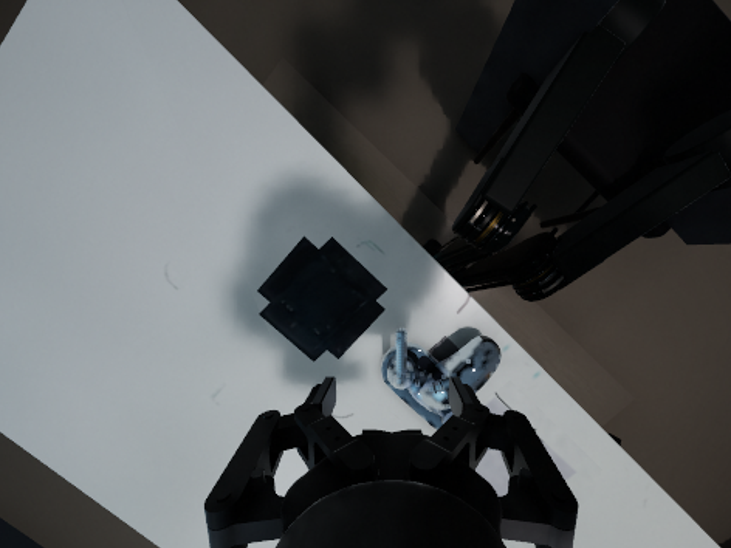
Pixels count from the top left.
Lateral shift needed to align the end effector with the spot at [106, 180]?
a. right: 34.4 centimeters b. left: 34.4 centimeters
b. left: 34.4 centimeters
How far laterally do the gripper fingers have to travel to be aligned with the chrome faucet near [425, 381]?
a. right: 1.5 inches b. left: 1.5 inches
a. right: 1.5 inches
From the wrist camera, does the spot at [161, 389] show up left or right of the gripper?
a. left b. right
a. left
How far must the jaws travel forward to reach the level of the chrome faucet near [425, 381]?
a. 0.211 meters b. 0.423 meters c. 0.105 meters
c. 0.105 meters
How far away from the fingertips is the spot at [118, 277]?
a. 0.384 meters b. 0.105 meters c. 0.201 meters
a. 0.384 meters
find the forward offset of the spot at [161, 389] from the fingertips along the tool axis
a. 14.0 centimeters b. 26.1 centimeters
a. 14.0 centimeters
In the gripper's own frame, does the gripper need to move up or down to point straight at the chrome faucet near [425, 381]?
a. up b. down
b. down
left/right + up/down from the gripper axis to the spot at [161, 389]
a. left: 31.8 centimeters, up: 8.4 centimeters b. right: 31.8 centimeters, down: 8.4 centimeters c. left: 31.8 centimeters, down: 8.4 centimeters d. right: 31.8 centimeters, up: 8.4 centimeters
c. left: 31.8 centimeters, down: 8.4 centimeters
